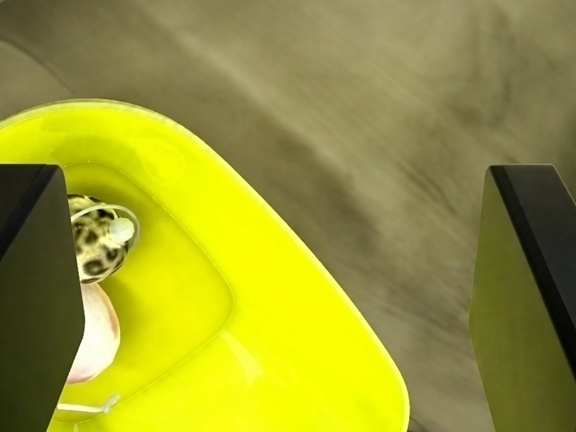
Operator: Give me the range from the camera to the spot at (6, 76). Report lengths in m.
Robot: roughly 0.311 metres
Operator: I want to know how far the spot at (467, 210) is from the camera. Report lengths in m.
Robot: roughly 0.374 metres
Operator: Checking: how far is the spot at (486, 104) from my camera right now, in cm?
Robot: roughly 35.1 centimetres
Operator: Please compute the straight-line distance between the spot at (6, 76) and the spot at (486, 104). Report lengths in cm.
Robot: roughly 18.6 centimetres
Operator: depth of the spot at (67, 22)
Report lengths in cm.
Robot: roughly 30.6 centimetres
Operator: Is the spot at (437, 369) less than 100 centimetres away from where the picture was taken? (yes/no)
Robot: yes
